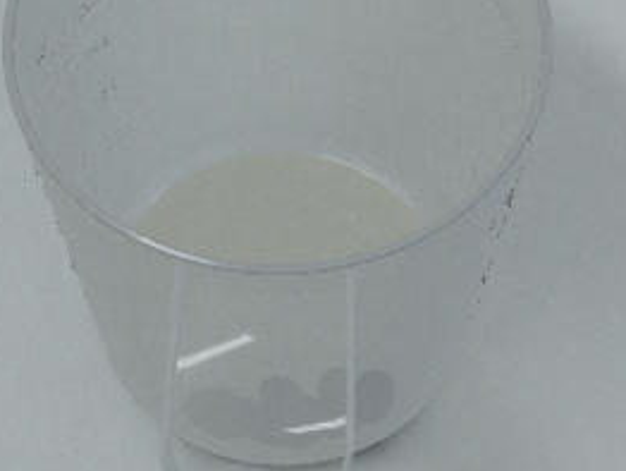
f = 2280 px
Prompt: How far off is the clear plastic measuring cup seen at <295, 154> from whoever took this picture?
Response: 16.8 in

Prompt: what's the real distance the surface at <452, 441> to the clear plastic measuring cup seen at <295, 154>
Response: 2.5 in

Prompt: Quick check: how far is the surface at <557, 295> from the surface at <622, 125>?
Response: 1.5 in

Prompt: What's the range from the camera to the surface at <452, 441>?
Response: 15.7 in

Prompt: Distance of the surface at <622, 125> from the lens?
Response: 17.0 in

Prompt: If I'm looking through this camera, how far away is the surface at <87, 457>?
Response: 15.6 in

Prompt: Please tell me the depth of the surface at <557, 295> as seen from the camera.
Response: 16.3 in

Prompt: What's the camera depth reading for the surface at <32, 393>?
Response: 15.9 in

